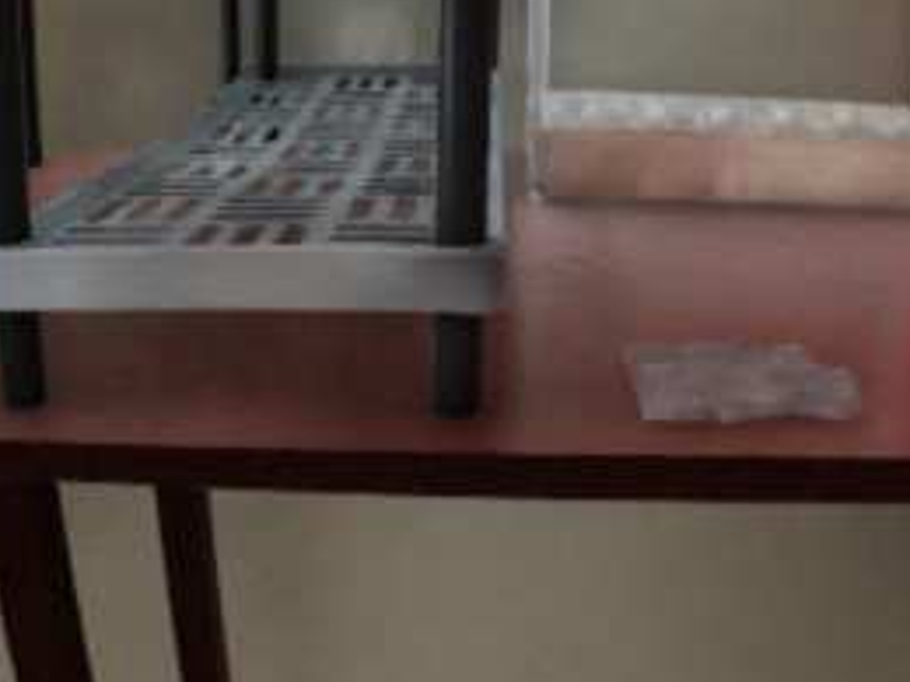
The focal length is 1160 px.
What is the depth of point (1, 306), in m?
0.452
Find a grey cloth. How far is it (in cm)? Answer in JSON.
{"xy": [670, 372], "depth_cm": 50.1}
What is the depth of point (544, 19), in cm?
79.4
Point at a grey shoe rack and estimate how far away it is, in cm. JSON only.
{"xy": [120, 278], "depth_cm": 44.6}
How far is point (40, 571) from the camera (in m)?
0.773
